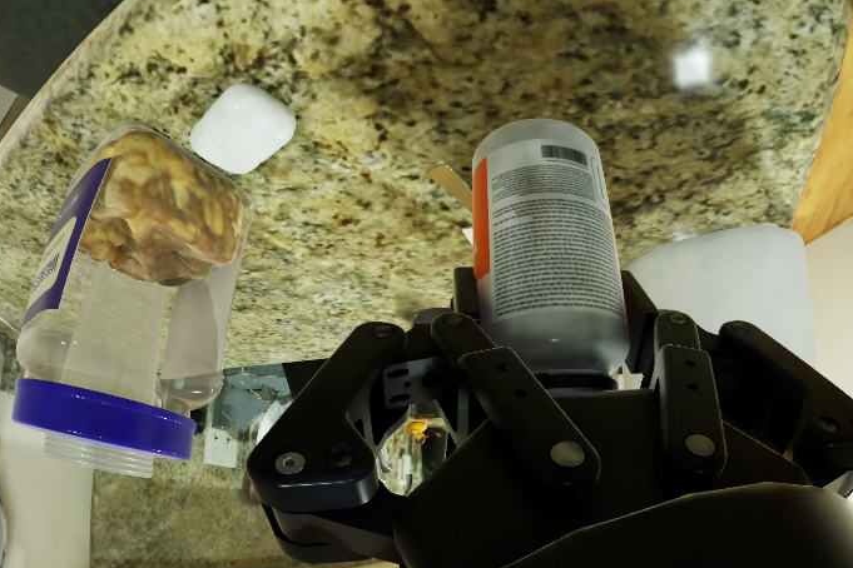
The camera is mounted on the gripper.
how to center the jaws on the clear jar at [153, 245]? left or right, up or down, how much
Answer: left by 19.1 cm and up by 0.5 cm
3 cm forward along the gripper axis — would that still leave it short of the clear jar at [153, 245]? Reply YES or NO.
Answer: YES
